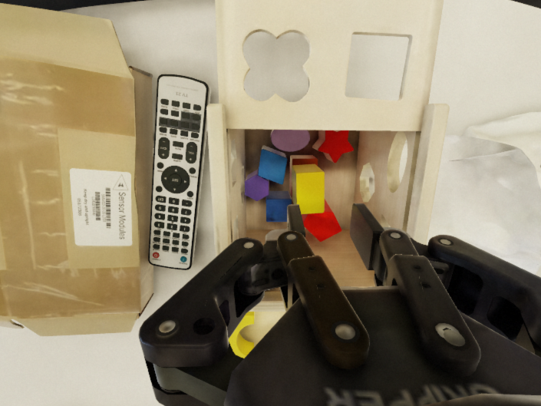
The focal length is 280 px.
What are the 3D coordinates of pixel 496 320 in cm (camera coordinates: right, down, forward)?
(8.3, 4.3, 10.2)

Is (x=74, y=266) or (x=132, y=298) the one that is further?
(x=132, y=298)

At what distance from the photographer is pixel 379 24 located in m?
0.158

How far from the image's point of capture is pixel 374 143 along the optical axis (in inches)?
9.88

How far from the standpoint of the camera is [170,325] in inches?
3.06

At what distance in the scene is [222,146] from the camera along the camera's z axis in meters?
0.165

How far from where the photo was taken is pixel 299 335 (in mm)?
77

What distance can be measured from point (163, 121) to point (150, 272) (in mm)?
179

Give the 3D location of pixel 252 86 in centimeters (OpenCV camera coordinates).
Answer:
(-1.8, -12.0, 28.9)

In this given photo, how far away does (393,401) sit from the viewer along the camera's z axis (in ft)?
0.198

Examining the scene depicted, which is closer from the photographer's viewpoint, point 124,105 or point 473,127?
point 124,105

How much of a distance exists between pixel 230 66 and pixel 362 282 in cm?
17.7

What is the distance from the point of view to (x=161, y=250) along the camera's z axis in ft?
1.039

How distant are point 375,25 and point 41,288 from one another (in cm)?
36.0

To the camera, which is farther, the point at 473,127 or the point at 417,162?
the point at 473,127

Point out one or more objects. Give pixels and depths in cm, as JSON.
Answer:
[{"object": "remote control", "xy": [187, 150], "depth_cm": 28.4}, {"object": "red star block", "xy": [332, 140], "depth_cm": 26.1}, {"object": "purple hexagon block", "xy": [261, 191], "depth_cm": 27.4}, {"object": "blue block", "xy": [274, 166], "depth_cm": 26.2}, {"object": "yellow oblong block", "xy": [308, 188], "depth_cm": 23.6}]

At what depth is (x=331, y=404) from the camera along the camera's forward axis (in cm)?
6.0

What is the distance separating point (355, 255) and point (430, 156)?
0.121m
